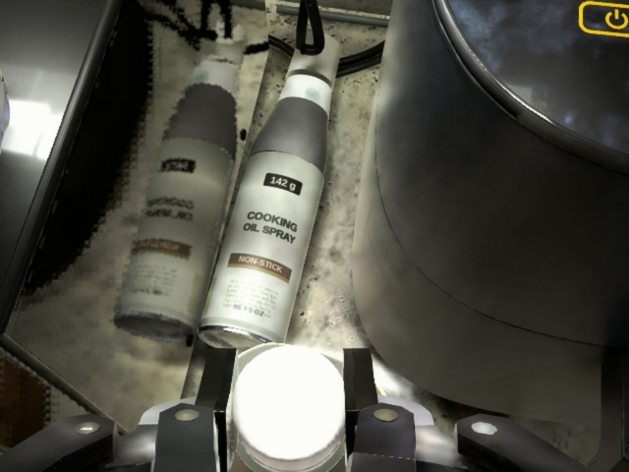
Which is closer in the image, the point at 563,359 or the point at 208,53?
the point at 563,359

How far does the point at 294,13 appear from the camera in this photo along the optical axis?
59.3 cm

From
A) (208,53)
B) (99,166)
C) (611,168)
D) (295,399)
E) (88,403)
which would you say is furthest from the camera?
(208,53)

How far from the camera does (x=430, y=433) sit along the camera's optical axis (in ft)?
0.537

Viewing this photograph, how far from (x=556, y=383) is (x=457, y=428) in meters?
0.256

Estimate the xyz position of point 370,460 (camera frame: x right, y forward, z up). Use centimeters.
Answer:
(1.0, 13.4, -3.9)

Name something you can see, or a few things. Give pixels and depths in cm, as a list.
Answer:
- cords (348, 61): 57.5 cm

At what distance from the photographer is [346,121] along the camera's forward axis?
561 millimetres

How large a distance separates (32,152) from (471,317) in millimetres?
201

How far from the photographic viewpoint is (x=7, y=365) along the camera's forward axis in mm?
217

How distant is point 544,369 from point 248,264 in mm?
179

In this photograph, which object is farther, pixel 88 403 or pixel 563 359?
pixel 563 359

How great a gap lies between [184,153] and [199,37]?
54 millimetres

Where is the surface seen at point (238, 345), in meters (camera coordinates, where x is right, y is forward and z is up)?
(-0.047, 0.485, -0.068)

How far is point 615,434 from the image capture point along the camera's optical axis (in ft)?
1.059

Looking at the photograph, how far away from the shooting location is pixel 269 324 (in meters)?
0.452

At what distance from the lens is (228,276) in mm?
461

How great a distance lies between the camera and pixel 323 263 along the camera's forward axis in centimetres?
51.7
